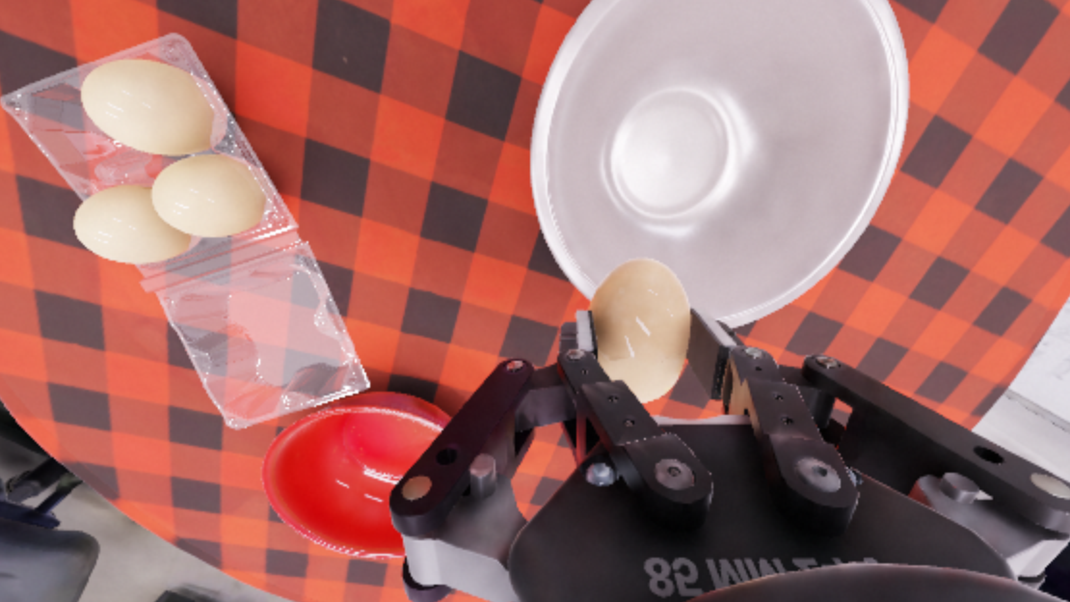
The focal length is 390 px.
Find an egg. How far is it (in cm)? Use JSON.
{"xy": [631, 300], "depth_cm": 14.8}
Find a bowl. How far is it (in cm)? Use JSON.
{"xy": [766, 83], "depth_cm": 24.4}
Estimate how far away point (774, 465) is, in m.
0.075
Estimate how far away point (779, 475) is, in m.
0.072
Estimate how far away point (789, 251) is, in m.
0.252
